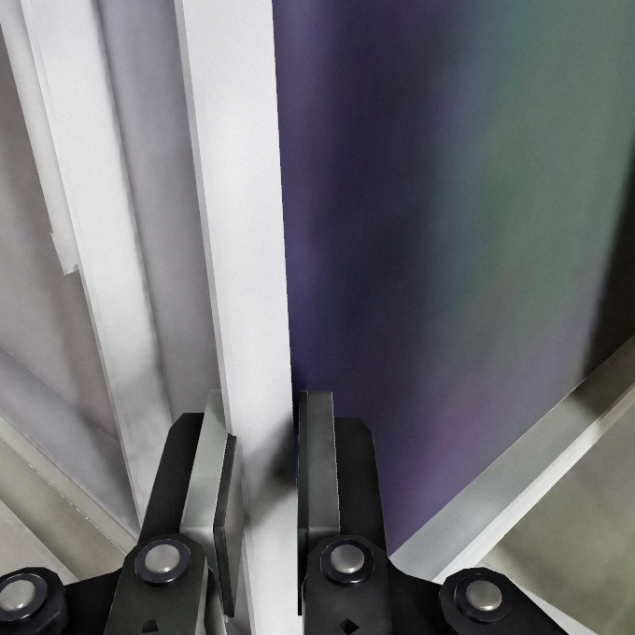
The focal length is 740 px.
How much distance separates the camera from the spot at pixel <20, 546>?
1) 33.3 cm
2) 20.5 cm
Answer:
1) 33.3 cm
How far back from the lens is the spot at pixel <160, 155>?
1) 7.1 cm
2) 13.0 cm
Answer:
2) 13.0 cm
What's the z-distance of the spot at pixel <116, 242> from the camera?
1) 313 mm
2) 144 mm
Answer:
2) 144 mm
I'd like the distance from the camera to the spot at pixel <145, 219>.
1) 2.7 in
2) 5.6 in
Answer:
2) 5.6 in
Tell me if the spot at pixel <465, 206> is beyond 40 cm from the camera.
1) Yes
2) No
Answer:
2) No
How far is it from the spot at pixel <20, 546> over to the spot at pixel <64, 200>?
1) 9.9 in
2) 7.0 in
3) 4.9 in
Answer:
1) 9.9 in
